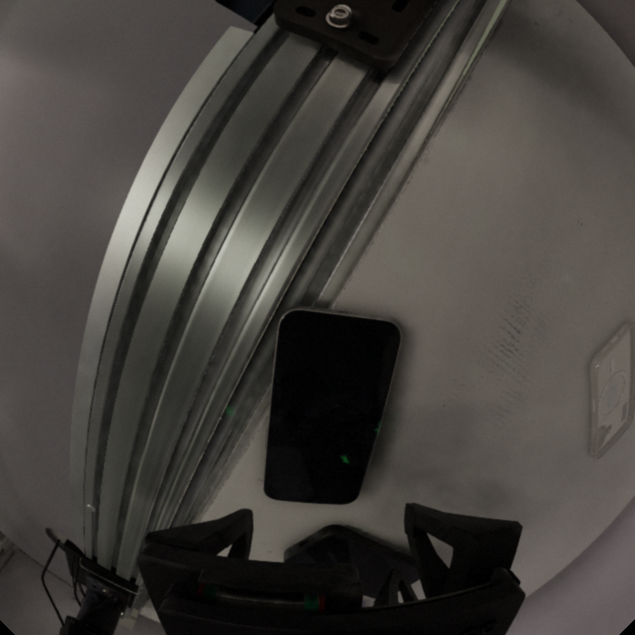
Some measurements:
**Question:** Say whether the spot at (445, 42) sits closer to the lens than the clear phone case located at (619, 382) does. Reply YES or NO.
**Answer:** YES.

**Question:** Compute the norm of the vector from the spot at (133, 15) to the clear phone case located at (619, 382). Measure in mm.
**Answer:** 516 millimeters.

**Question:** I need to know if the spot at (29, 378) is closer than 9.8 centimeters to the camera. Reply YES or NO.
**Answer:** NO.

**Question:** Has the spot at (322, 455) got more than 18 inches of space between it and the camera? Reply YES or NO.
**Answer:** NO.

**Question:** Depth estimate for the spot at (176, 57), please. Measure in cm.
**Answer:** 12.0 centimeters.

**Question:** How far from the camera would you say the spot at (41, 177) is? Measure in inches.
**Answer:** 5.2 inches.

